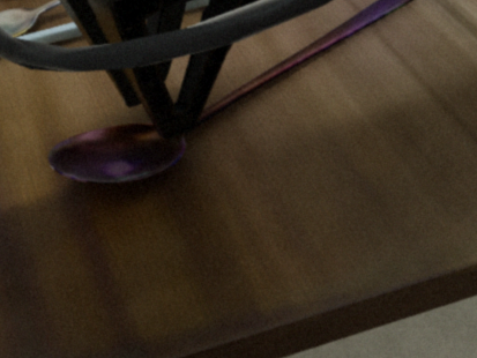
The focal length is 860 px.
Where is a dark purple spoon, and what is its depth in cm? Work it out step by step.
Pixel: (96, 159)
Edge pixels: (49, 163), (184, 146)
Size in pixels = √((184 - 49)² + (163 - 146)²) = 136 px
True size ≈ 5.3 cm
Distance from the camera = focal length × true size / size in pixels = 860 × 5.3 / 136 = 33.5 cm
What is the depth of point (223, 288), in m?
0.293
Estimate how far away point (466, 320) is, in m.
1.187
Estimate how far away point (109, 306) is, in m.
0.291
